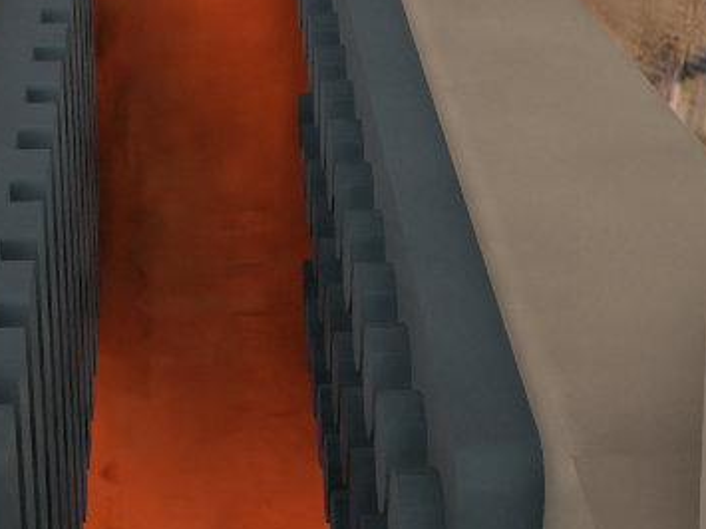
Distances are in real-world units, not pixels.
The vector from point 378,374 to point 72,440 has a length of 2.1 centimetres.
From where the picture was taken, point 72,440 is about 7.6 centimetres away.
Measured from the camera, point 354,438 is 6.7 centimetres away.
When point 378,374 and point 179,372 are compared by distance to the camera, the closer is point 378,374.
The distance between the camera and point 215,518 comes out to 9.6 centimetres.
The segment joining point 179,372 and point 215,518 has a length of 0.7 centimetres.
